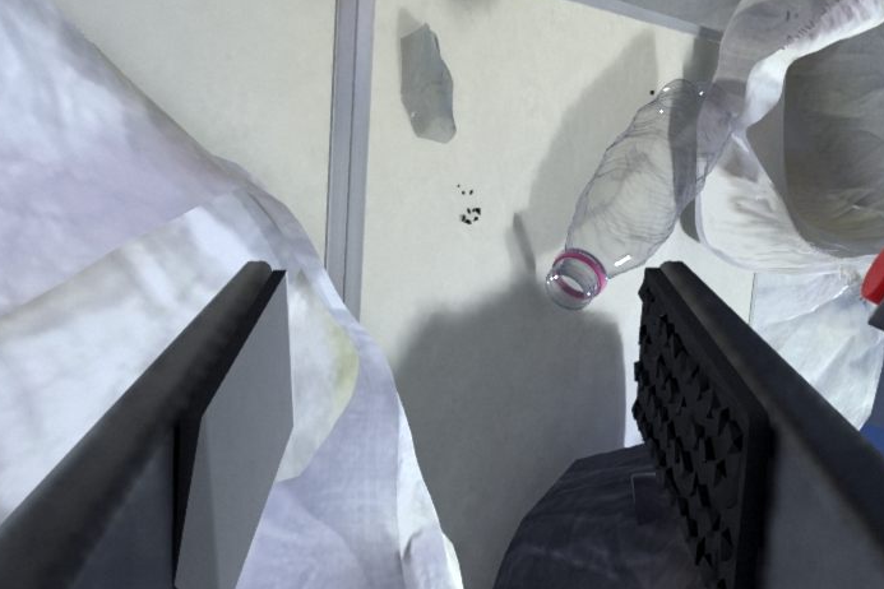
The clear plastic bottle at (621,193) is roughly 5.5 cm across.
For the clear plastic bottle at (621,193) versus the translucent grey scrap, the deeper object is the clear plastic bottle.
